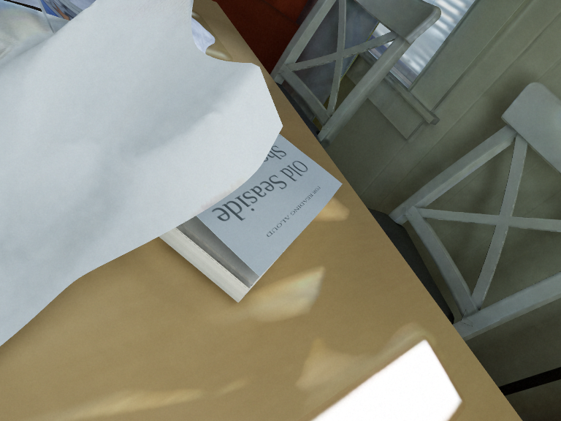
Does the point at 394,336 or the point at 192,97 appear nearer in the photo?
the point at 192,97

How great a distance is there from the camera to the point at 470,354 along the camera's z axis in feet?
0.628

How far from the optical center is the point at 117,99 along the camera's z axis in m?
0.107

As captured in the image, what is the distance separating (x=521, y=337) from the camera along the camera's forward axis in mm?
722

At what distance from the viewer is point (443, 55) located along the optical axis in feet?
2.653

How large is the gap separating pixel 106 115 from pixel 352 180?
3.625 ft

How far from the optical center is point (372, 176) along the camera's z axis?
42.19 inches

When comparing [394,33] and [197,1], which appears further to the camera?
[394,33]

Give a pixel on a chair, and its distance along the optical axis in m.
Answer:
(404, 12), 0.747 m

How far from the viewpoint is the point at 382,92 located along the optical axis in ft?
3.225

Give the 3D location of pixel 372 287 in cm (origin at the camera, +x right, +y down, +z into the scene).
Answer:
(6.5, 5.3, 19.5)

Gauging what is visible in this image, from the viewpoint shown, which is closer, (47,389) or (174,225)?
(174,225)

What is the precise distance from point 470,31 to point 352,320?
93.4 centimetres

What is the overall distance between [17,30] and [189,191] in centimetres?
12.8

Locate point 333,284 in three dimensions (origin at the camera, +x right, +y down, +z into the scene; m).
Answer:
(0.035, 0.047, 0.182)

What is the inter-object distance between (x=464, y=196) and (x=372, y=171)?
13.59 inches

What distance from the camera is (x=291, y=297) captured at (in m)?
0.163

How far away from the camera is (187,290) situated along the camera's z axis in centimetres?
14.3
